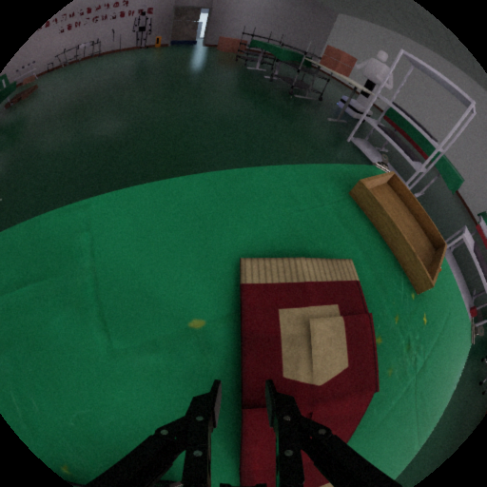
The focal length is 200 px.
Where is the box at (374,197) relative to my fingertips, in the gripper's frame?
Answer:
In the end effector's own frame, reaching the box at (374,197) takes a move of 229 mm to the right, 209 mm up and 147 mm forward.
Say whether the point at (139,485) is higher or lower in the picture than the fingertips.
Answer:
In the picture, the point at (139,485) appears lower than the fingertips.
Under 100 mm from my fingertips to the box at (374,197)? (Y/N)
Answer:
N
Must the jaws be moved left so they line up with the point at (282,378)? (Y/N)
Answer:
N
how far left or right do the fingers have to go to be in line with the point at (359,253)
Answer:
It's 176 mm to the right.
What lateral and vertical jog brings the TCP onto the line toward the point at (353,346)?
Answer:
Approximately 110 mm to the right and 13 mm up.
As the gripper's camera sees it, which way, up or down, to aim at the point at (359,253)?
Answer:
Go up.
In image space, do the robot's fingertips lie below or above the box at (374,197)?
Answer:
In the camera image, the robot's fingertips are below the box at (374,197).
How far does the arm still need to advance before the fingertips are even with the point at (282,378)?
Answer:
Roughly 19 mm.
